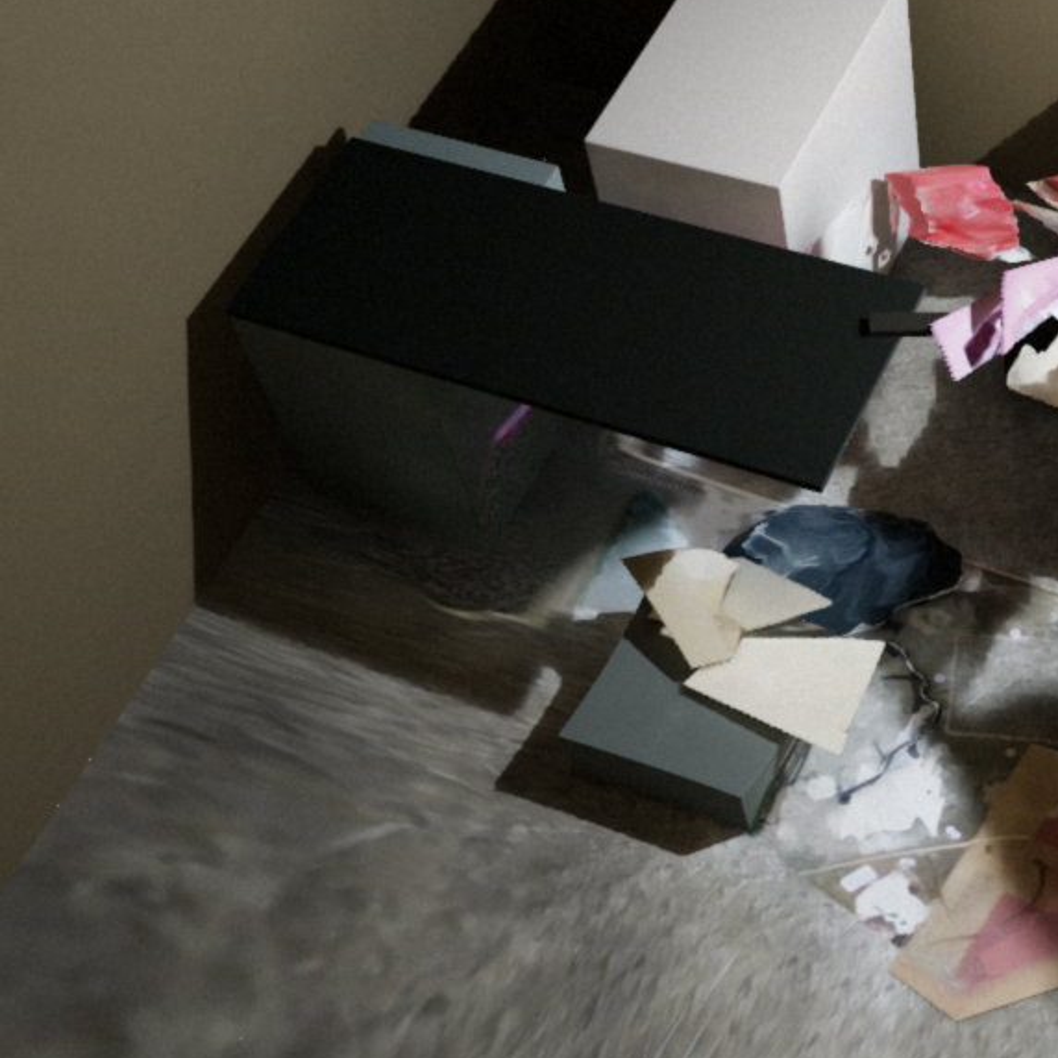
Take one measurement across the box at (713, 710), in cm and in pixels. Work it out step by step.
Actual size ≈ 51.8 cm
Edges: (679, 806), (764, 568)
Size in the image = √((764 − 679)² + (806 − 568)²) = 253 px
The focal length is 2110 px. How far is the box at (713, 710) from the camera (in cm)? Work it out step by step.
Depth = focal length × actual size ÷ size in the image = 2110 × 51.8 ÷ 253 = 432.0 cm
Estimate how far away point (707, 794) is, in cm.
416.6
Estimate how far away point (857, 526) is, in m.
4.487
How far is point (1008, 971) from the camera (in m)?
3.984
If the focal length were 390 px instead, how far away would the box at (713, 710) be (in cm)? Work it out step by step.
Depth = focal length × actual size ÷ size in the image = 390 × 51.8 ÷ 253 = 79.8 cm
